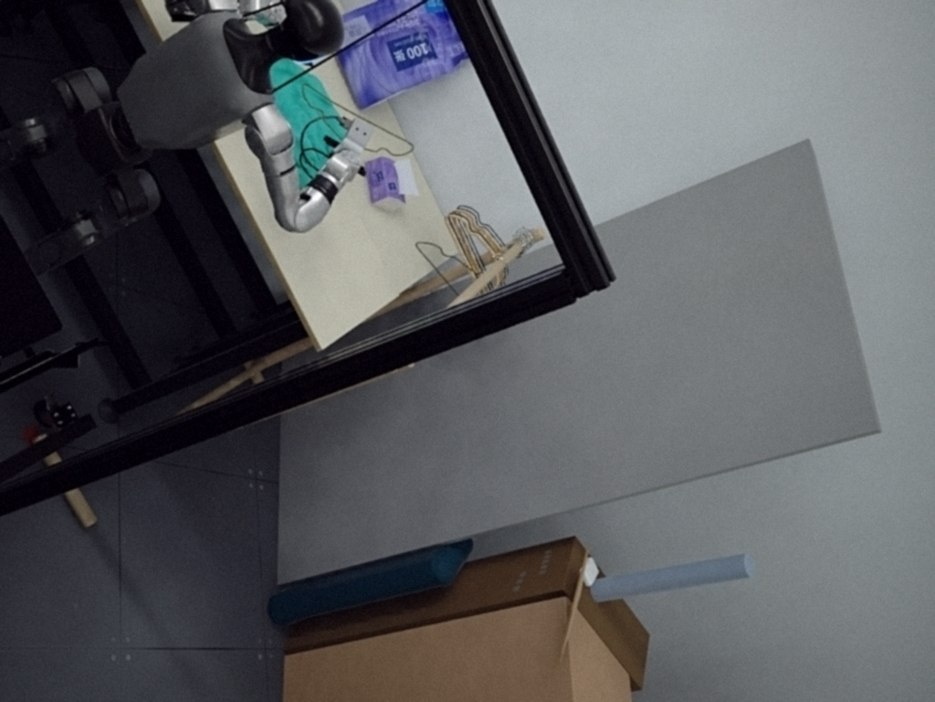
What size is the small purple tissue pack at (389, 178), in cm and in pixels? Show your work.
True size ~ 13.8 cm
Edge pixels: (384, 157), (398, 208)
Size in the image = sqrt((398 - 384)**2 + (208 - 157)**2) = 53 px
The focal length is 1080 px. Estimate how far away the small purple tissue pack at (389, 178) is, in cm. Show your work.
Depth = focal length * true size / size in the image = 1080 * 13.8 / 53 = 281.2 cm
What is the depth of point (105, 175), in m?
2.26
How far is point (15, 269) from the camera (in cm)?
224.7
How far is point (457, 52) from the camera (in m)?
2.90
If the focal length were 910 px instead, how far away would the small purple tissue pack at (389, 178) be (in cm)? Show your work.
Depth = focal length * true size / size in the image = 910 * 13.8 / 53 = 236.9 cm
